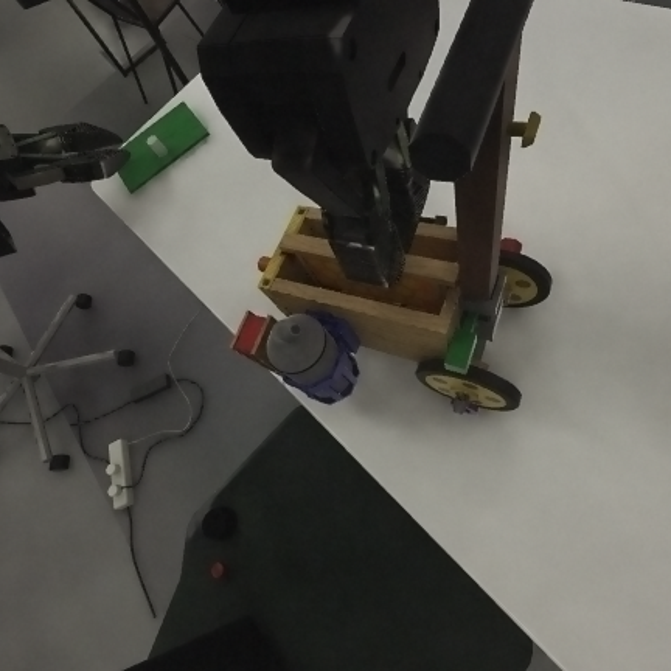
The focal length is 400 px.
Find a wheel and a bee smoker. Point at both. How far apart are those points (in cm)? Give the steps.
Wheel: pixel (480, 387), depth ≈ 28.3 cm
Bee smoker: pixel (308, 344), depth ≈ 26.2 cm
Offset in the image plane ≈ 12.4 cm
Depth offset = 28.3 − 26.2 = 2.1 cm
Total distance = √(offset in the image plane² + depth offset²) = √(12.4² + 2.1²) = 12.6 cm
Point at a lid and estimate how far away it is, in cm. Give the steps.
Location: (173, 137)
Edge pixels: (119, 176), (197, 117)
Size in pixels = √((197 − 119)² + (176 − 117)²) = 98 px
Actual size ≈ 15.0 cm
Distance = focal length × actual size ÷ size in pixels = 400 × 15.0 ÷ 98 = 61.2 cm
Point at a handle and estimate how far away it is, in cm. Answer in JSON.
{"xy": [474, 103], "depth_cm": 11.0}
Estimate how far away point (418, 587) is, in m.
0.700
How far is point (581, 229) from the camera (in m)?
0.376
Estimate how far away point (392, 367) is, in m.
0.378
